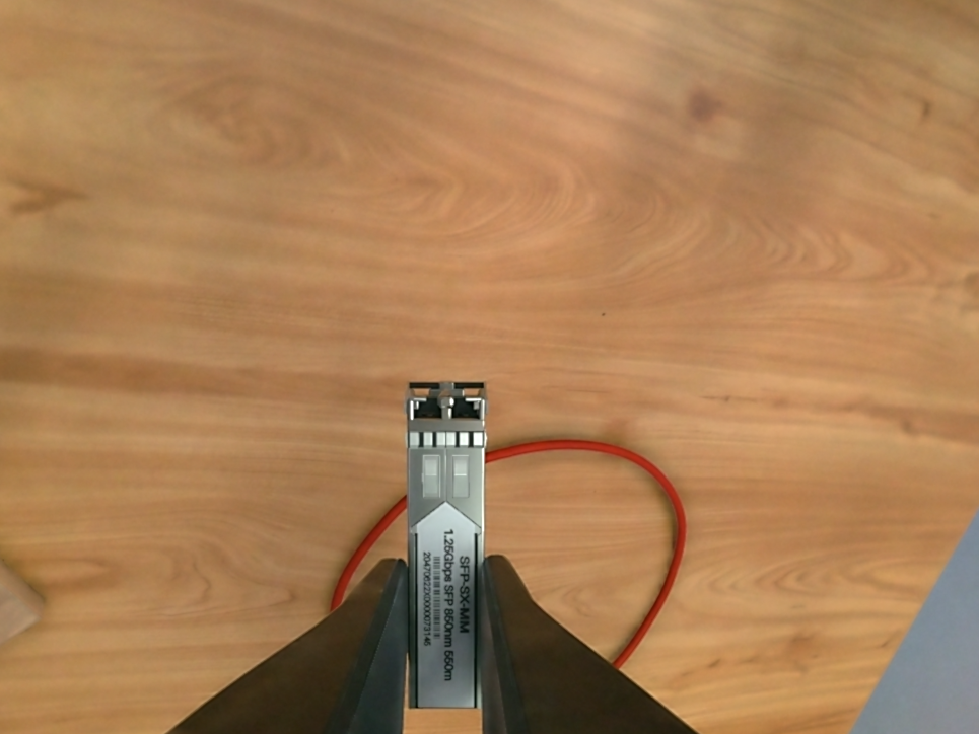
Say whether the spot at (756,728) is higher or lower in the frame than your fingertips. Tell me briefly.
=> In the frame, the spot at (756,728) appears lower than the fingertips.
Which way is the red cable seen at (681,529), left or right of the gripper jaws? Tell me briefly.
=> Right, that's it.
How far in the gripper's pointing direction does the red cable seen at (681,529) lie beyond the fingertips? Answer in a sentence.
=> It's 323 mm.
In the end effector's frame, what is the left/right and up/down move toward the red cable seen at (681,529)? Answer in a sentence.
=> Move 123 mm right and 76 mm down.
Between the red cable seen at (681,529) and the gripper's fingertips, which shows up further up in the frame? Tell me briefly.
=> The red cable seen at (681,529) is further up in the frame.
